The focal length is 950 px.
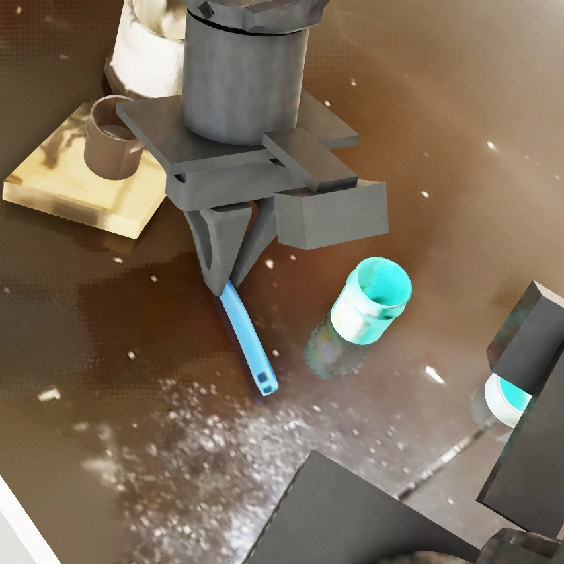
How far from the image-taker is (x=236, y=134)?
441 mm

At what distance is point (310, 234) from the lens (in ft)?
1.280

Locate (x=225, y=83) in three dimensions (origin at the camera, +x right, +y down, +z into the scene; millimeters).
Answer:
(-26, -89, 428)

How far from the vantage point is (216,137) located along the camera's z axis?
1.456ft

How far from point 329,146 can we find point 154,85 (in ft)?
0.495

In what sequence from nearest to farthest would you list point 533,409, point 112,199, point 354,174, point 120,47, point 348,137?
point 533,409 < point 354,174 < point 348,137 < point 112,199 < point 120,47

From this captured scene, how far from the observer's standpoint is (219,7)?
1.335 ft

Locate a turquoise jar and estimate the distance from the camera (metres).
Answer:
(375,299), 0.535 metres

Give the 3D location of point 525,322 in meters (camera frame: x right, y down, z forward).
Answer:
(0.063, 0.010, 0.243)

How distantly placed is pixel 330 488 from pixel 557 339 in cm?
7.0

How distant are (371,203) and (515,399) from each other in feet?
0.651

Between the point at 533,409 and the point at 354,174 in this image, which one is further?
the point at 354,174

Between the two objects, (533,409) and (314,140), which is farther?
(314,140)

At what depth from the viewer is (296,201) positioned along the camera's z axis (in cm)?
39.0

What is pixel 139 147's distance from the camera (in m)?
0.509

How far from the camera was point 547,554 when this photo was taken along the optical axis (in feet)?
0.382

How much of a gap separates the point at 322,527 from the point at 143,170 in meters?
0.336

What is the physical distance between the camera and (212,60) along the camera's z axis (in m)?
0.424
